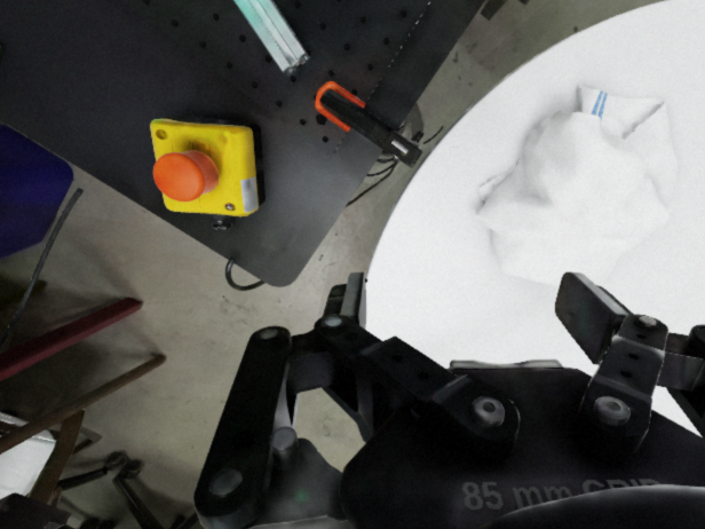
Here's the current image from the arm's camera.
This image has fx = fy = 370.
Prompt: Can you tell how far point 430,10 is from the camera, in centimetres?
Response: Its depth is about 34 cm.

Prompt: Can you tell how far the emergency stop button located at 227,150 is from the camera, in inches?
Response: The depth is 13 in.

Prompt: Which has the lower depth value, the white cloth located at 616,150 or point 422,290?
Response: The white cloth located at 616,150 is closer.

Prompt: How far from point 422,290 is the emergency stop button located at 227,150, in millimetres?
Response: About 298 mm.

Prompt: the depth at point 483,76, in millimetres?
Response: 1048 mm.

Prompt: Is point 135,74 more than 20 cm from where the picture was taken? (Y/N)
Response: Y

